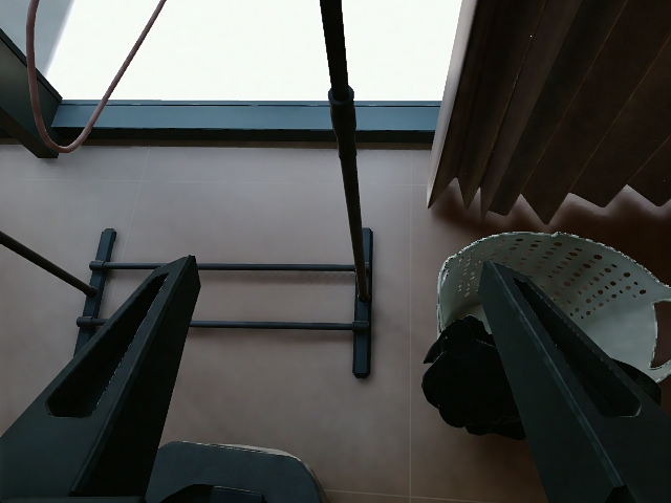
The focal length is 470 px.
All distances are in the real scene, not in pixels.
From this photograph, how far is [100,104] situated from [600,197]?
1187 millimetres

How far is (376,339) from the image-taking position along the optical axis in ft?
3.740

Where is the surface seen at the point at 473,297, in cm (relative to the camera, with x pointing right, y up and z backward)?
(32.9, -10.9, -113.0)

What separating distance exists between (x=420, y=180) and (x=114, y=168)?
0.888m

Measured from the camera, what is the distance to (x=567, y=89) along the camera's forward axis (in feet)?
2.618

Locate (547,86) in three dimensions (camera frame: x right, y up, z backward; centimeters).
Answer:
(36.6, 28.5, -81.8)

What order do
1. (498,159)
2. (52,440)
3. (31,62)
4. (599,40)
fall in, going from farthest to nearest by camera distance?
(498,159)
(599,40)
(31,62)
(52,440)

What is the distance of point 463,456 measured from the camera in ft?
3.374

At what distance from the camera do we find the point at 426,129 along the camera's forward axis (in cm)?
128.3

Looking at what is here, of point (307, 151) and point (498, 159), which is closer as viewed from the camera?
point (498, 159)

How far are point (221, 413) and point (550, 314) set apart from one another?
1104 millimetres

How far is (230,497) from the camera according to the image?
77.5 cm

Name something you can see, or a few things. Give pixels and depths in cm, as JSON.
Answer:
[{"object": "clothes rack", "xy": [364, 279], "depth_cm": 101.7}, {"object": "wire hanger", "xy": [29, 28], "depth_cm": 24.1}, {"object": "black garment", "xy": [477, 405], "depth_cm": 76.6}]

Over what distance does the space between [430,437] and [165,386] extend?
41.38 inches

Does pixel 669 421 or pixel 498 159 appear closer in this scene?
pixel 669 421

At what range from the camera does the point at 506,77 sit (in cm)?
82.7

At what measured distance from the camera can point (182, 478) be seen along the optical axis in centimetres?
79.7

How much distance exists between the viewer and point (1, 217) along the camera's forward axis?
1357 mm
